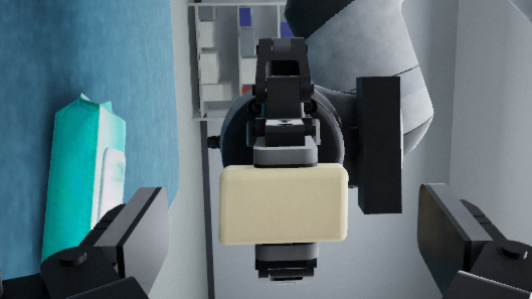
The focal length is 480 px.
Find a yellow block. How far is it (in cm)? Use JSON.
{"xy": [248, 193], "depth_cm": 15.5}
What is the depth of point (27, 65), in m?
0.385
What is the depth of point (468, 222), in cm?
11.7
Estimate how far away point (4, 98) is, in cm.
35.2
